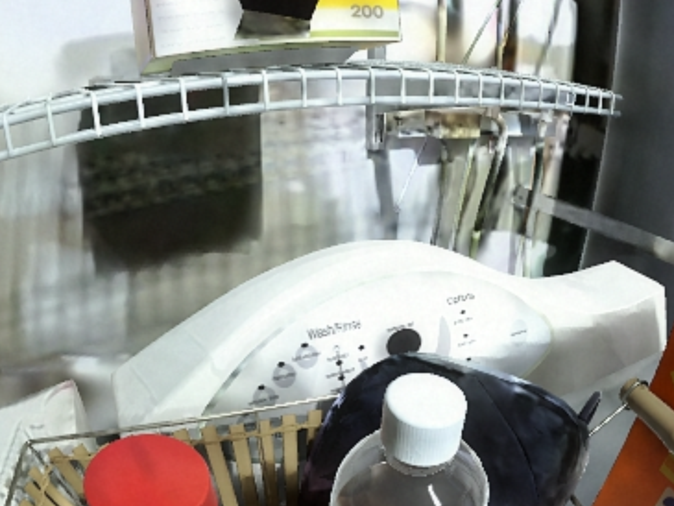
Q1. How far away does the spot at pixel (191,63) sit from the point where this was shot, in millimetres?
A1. 342 mm

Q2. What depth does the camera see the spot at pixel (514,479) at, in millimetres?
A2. 264 mm

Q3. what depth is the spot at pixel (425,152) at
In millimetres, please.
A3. 799 mm

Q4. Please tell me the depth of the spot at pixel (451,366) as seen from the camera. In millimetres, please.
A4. 316 mm

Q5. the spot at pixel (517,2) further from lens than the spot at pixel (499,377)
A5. Yes

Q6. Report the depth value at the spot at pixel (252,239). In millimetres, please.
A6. 699 mm

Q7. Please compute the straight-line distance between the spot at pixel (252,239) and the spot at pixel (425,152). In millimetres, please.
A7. 313 mm

